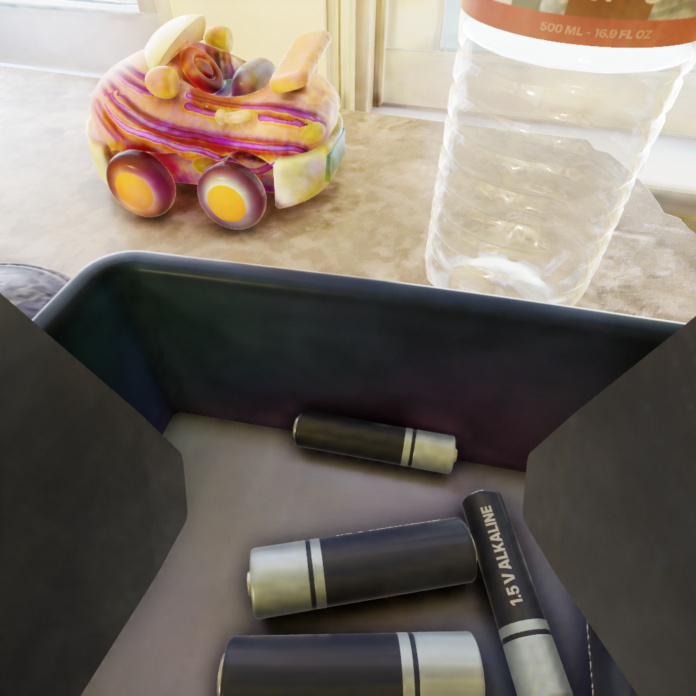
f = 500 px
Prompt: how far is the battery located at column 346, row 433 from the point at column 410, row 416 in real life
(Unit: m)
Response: 0.018 metres

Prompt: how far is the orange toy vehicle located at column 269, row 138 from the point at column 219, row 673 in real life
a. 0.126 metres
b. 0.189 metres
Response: b. 0.189 metres

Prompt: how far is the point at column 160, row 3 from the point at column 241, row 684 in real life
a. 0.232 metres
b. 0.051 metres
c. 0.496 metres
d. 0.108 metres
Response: c. 0.496 metres

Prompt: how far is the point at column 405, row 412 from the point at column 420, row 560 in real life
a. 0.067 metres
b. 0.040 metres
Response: b. 0.040 metres

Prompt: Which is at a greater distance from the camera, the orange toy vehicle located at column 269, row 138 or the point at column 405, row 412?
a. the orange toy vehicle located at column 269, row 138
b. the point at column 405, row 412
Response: a. the orange toy vehicle located at column 269, row 138

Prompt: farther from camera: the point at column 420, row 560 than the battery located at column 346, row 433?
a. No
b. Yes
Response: a. No

